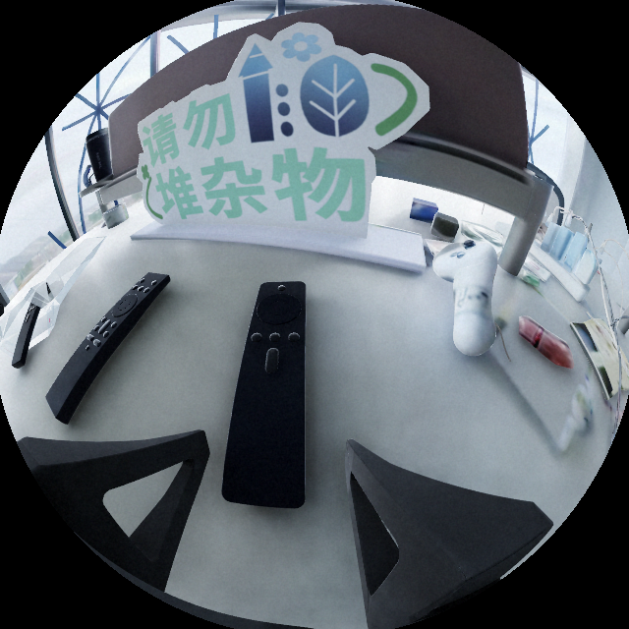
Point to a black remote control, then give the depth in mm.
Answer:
[267, 394], 106 mm

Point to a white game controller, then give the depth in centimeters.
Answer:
(450, 265), 17.8 centimeters

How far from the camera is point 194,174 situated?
23.5cm

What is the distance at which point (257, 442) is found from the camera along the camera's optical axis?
0.088 m

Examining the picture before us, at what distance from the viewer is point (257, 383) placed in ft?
0.362

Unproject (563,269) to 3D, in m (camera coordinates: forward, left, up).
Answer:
(0.209, -0.439, 0.079)

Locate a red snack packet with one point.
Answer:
[561, 351]

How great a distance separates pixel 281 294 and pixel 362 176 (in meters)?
0.146

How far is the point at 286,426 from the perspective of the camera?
0.094 metres

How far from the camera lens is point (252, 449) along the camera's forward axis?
0.085 meters

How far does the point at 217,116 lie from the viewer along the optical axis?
0.557 feet

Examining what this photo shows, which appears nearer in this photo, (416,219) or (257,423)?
(257,423)

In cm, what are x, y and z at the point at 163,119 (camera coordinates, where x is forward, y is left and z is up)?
(17.4, 21.0, 27.2)

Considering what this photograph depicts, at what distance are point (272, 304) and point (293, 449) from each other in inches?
3.82

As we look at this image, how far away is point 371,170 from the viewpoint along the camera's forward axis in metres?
0.183

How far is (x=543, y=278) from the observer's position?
21.3 cm

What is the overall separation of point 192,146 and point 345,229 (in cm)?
23.4

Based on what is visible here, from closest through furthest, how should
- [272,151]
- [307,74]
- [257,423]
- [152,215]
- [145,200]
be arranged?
1. [257,423]
2. [307,74]
3. [272,151]
4. [145,200]
5. [152,215]

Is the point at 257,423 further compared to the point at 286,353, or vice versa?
the point at 286,353

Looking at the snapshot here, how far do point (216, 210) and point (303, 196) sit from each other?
0.136m
